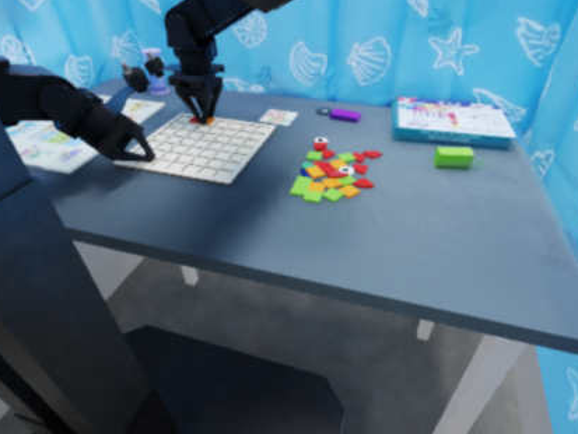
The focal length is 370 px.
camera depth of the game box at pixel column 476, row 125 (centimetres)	70
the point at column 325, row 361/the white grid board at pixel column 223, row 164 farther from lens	point at column 325, row 361
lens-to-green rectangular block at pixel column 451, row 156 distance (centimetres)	61
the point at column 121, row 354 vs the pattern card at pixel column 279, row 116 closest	point at column 121, row 354
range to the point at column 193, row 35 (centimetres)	65
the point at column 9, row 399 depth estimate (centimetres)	44
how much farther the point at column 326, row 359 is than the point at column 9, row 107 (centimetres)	69
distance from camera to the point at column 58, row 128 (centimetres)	54
